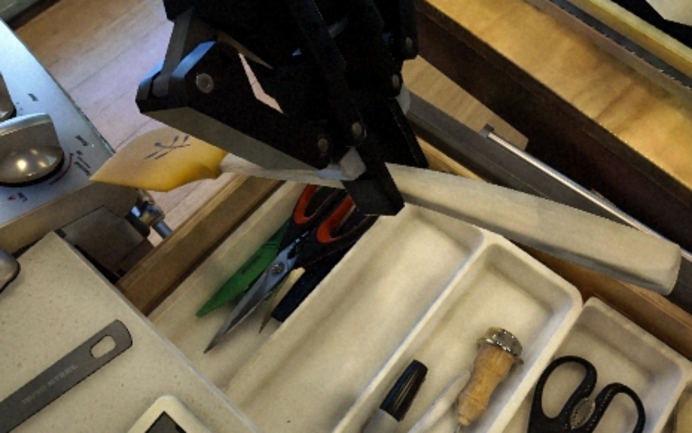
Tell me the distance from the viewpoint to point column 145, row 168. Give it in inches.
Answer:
12.2
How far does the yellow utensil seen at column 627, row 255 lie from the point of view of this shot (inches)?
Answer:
6.9
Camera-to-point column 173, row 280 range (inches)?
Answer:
19.5
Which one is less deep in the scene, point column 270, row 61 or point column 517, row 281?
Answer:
point column 270, row 61
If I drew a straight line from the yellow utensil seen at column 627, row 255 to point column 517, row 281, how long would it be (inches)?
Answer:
13.7
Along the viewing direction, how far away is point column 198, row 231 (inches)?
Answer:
18.8
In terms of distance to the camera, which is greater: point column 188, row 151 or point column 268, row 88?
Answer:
point column 188, row 151
